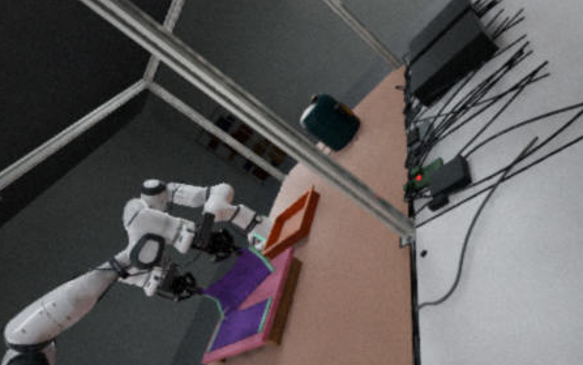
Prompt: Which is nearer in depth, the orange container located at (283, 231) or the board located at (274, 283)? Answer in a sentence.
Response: Between the orange container located at (283, 231) and the board located at (274, 283), the one that comes first in depth is the board.

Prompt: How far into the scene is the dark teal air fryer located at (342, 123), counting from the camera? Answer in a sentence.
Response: Looking through the camera, the dark teal air fryer located at (342, 123) is about 153.9 centimetres away.

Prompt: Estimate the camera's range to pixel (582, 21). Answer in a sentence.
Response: Pixel (582, 21) appears at a camera distance of 69.1 centimetres.

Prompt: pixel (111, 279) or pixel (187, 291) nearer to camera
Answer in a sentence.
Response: The nearer to the camera, of pixel (111, 279) and pixel (187, 291), is pixel (111, 279).

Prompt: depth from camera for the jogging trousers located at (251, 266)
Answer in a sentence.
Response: The jogging trousers located at (251, 266) lies at roughly 118.9 centimetres from the camera.

